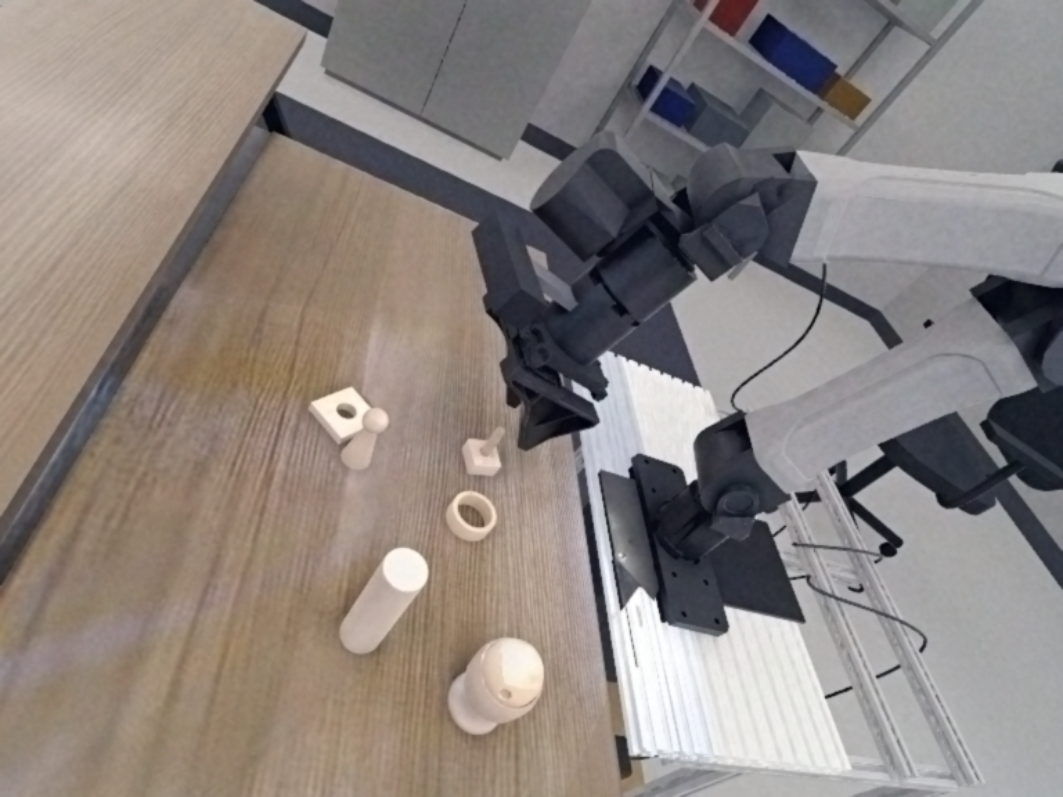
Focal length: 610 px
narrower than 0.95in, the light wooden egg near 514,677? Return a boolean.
false

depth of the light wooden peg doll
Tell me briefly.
Somewhere near 18.6in.

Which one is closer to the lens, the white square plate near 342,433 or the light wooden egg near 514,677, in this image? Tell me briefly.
The light wooden egg, it seems.

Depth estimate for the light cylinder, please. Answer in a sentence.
The camera is 14.4in from the light cylinder.

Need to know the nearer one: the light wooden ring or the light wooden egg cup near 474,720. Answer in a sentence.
It looks like the light wooden egg cup is nearer.

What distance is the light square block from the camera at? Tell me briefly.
Approximately 21.9in.

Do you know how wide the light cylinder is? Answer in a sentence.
My estimate is 1.1in.

